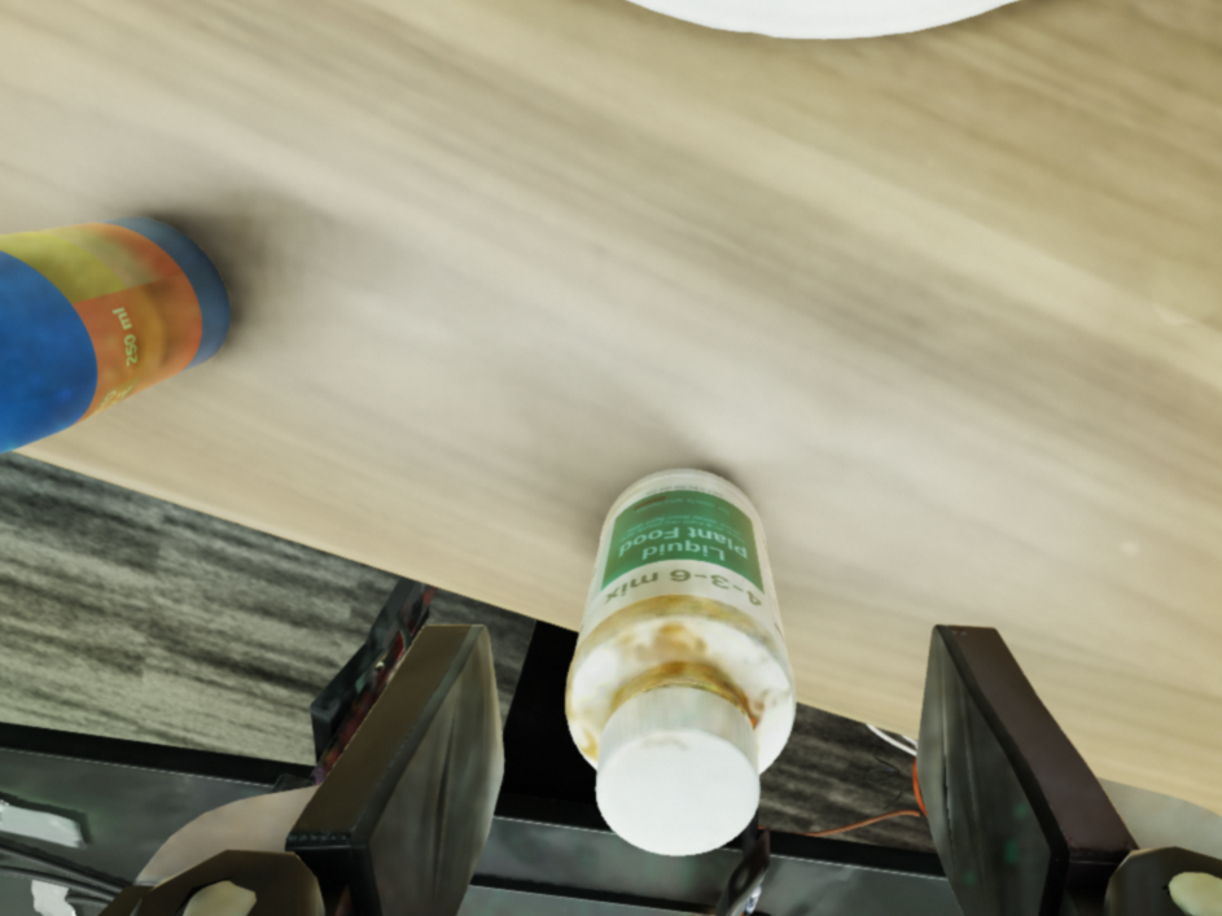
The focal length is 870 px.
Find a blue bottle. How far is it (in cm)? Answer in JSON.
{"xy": [78, 350], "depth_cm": 14.5}
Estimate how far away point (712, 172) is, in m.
0.18
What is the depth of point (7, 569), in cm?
139.3
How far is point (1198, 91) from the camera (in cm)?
18.0
